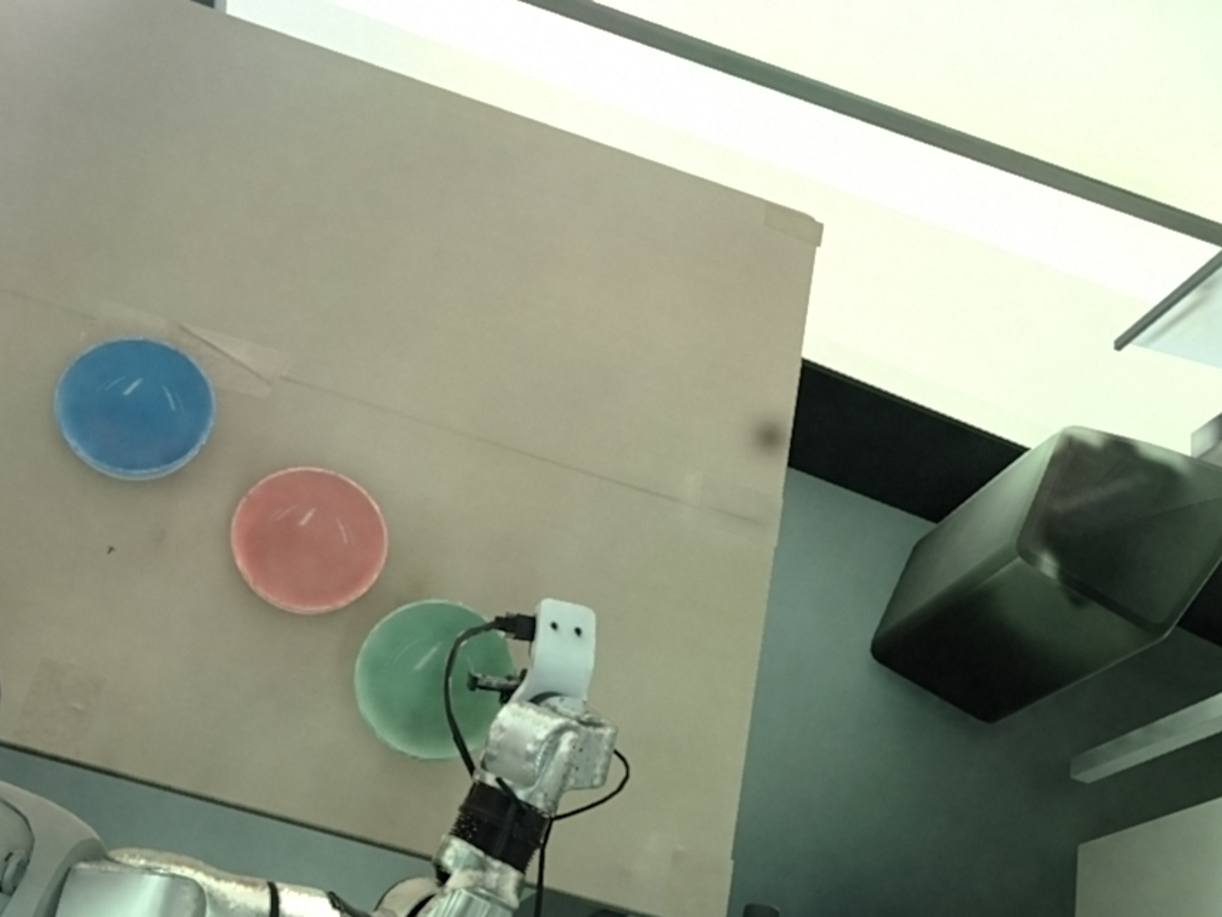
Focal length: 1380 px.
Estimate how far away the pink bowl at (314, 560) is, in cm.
120.0
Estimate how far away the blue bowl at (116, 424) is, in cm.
125.2
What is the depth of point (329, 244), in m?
1.38
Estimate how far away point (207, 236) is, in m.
1.35
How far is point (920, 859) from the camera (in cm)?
212.4
